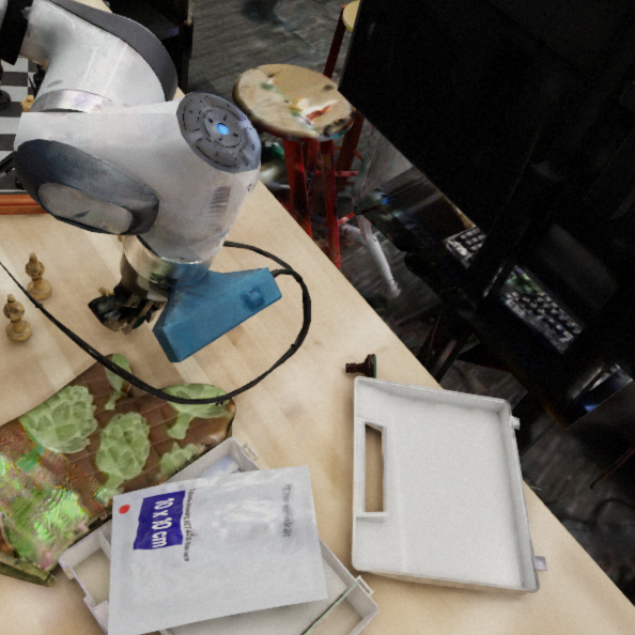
1. Check whether the distance from the camera to the surface at (208, 516) is below 15 in.
no
2. Checking: how far is the surface at (206, 632) from my camera right now? A rough figure will do.
around 22 in
3. The light pawn @ (17, 327) and the surface at (17, 17): which one is nearer to the camera?
the surface at (17, 17)
4. What's the depth of the surface at (177, 246) in this frame? A rough figure will do.
around 21 in
5. How far away from the viewer does the flat tray @ (486, 544) sit? A rough figure will do.
around 27 in
6. The surface at (507, 496) is how far from the camera? A rough figure will do.
around 29 in
